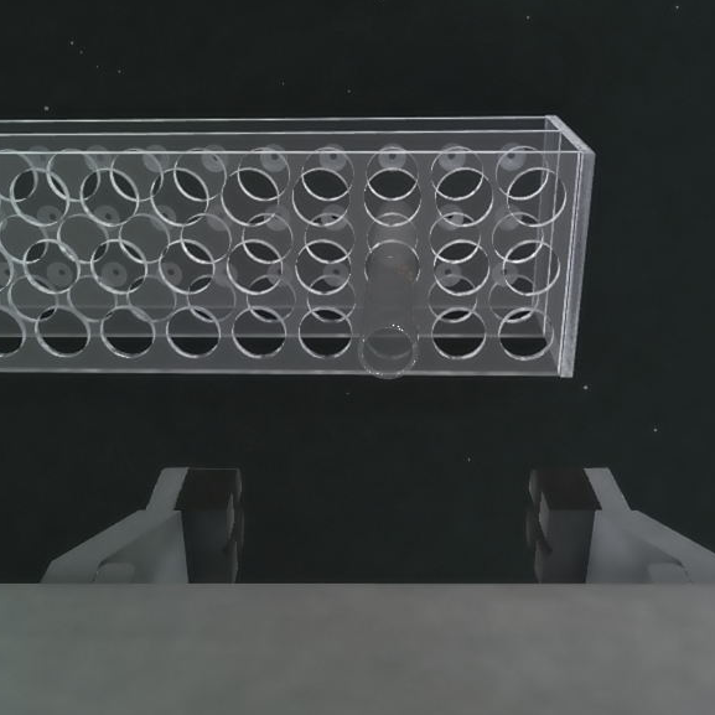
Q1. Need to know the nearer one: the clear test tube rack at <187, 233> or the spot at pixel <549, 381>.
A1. the clear test tube rack at <187, 233>

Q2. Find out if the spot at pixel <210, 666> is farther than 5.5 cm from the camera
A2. yes

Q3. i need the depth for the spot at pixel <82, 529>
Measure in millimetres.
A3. 440 mm

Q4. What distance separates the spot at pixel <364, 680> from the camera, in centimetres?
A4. 10.3 cm

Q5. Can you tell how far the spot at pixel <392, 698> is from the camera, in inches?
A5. 4.0 in

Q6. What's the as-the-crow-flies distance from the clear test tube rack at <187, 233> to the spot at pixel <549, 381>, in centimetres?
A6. 18.4 cm

